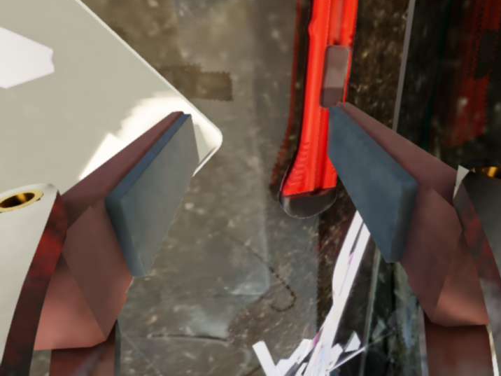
sideways and vertical correction to aim the gripper at the paper offcut strip at x=307, y=371? I need it in mm. Format: JSON Count right and down as positive.
Answer:
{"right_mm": 44, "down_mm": 271}
Is the paper strip at x=267, y=359 left or right of the gripper, and by how much? I need it in mm. Format: JSON Count right as positive.
Answer:
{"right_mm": 3}
Determine whether the gripper is lined up with the spot at x=332, y=17 to a tolerance of 32 millimeters. Format: JSON
Answer:
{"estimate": false}
Operator check: the spot at x=305, y=66 left or right of TCP? Format: JSON
Answer:
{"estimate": "right"}
Relative to the TCP, is the spot at x=9, y=52 off to the right? Format: JSON
Answer:
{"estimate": false}
What's the forward offset of the paper offcut strip at x=307, y=371 from the fingertips along the tool axis? I need it in mm. Format: JSON
Answer:
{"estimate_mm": 55}
